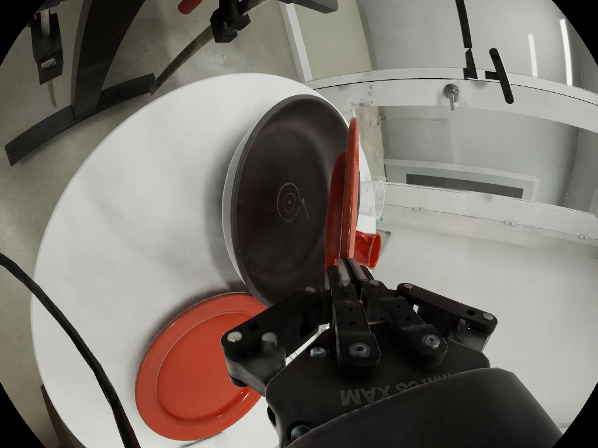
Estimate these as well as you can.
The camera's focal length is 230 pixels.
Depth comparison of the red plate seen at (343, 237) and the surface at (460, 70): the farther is the surface at (460, 70).
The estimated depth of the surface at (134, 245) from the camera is 18.0 centimeters.
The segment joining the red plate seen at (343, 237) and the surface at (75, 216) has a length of 21.8 centimeters.
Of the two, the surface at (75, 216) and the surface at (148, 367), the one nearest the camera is the surface at (75, 216).
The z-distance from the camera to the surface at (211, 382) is 26.1 centimeters.
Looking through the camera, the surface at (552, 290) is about 76.8 centimeters away.
